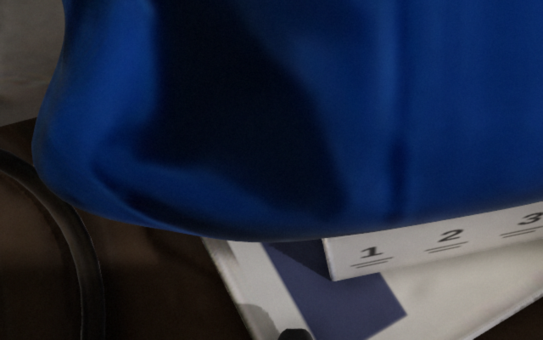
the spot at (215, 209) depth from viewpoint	0.07 meters
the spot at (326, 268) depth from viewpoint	0.12 meters
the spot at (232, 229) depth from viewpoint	0.08 meters
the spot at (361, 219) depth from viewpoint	0.07 meters
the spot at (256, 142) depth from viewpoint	0.06 meters
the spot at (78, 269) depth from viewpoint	0.14 meters
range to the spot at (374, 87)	0.06 meters
